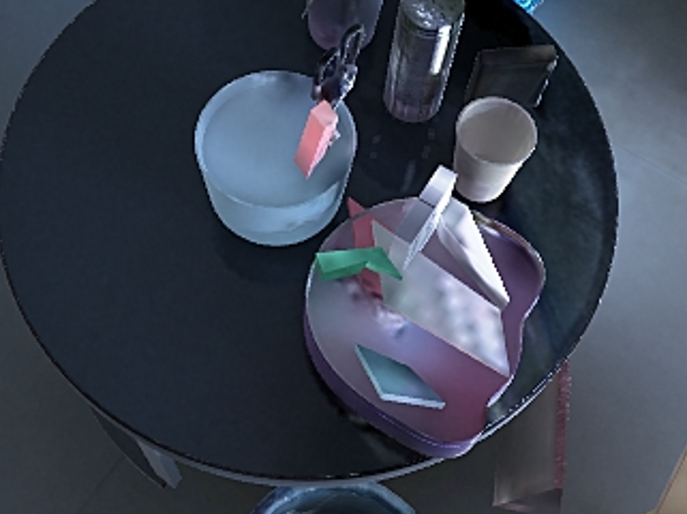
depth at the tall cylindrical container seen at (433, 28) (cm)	94.1
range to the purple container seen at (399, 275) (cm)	95.7
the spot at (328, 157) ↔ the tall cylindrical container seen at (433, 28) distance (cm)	17.5
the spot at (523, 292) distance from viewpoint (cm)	100.2
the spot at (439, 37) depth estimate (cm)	95.5
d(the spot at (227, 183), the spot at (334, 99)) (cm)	14.3
